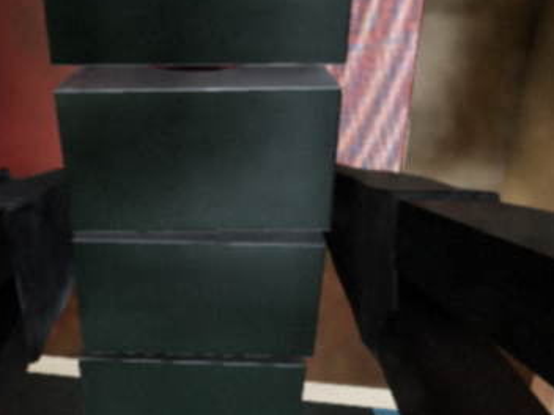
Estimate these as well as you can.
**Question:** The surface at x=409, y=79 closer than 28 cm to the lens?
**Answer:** yep

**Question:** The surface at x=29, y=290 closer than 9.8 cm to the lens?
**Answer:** yep

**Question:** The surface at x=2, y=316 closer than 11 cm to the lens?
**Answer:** yep

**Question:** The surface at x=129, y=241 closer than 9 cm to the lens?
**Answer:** yep

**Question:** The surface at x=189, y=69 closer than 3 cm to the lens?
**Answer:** nope

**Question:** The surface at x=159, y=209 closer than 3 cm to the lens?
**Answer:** nope

